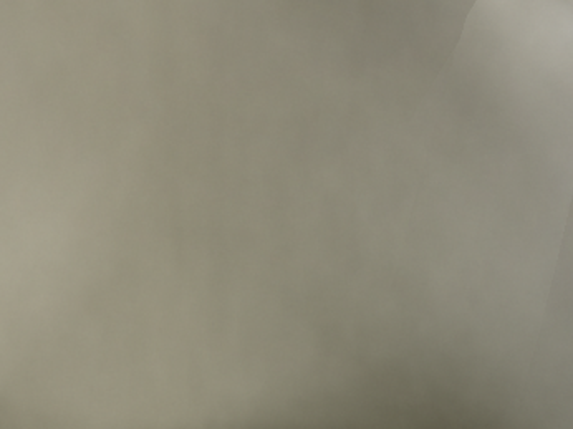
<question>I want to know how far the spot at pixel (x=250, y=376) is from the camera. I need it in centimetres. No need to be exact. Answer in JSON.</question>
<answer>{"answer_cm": 17}</answer>
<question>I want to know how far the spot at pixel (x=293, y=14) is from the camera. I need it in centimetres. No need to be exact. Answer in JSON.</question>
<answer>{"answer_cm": 12}</answer>
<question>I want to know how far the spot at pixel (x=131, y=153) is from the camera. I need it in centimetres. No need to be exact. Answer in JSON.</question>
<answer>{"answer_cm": 14}</answer>
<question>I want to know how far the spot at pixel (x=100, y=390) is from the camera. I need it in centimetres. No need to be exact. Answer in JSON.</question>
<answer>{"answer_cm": 17}</answer>
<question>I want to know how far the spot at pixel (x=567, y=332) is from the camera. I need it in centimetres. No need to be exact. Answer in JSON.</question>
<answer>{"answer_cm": 12}</answer>
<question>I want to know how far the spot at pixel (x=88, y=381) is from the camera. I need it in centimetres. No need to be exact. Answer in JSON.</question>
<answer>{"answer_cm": 16}</answer>
